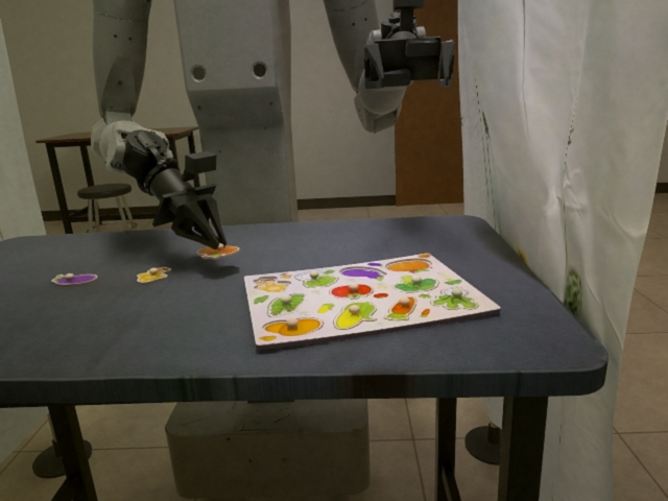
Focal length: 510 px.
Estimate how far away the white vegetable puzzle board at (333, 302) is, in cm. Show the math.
True span ≈ 29.6 cm
Edge pixels: (250, 313), (471, 285)
Span in the image = sqrt((471 - 250)^2 + (313 - 285)^2) = 223 px
Depth = focal length * true span / span in the image = 510 * 29.6 / 223 = 67.7 cm
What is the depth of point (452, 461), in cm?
117.0
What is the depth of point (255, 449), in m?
1.22
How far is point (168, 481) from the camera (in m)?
1.42
